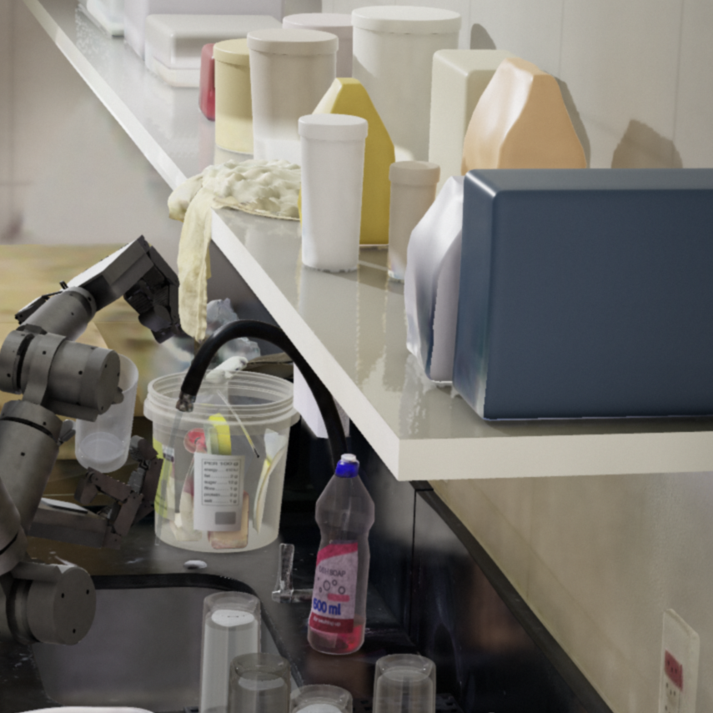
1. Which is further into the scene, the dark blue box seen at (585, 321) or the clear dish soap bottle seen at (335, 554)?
The clear dish soap bottle
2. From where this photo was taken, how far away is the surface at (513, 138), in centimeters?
238 centimetres
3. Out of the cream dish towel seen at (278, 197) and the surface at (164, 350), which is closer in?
The cream dish towel seen at (278, 197)
